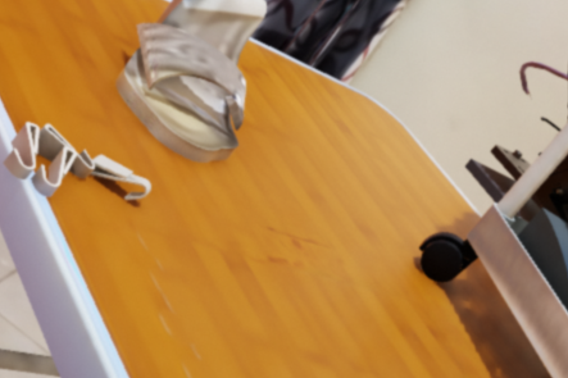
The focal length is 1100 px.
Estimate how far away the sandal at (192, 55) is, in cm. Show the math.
True size ≈ 8.1 cm
Opposite edges: (138, 36), (242, 74)
Size in the image = sqrt((242 - 138)^2 + (74 - 36)^2) = 111 px
Depth = focal length * true size / size in the image = 1100 * 8.1 / 111 = 80.3 cm
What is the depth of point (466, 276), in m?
0.93
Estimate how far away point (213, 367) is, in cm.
54.2
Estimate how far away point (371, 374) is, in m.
0.65
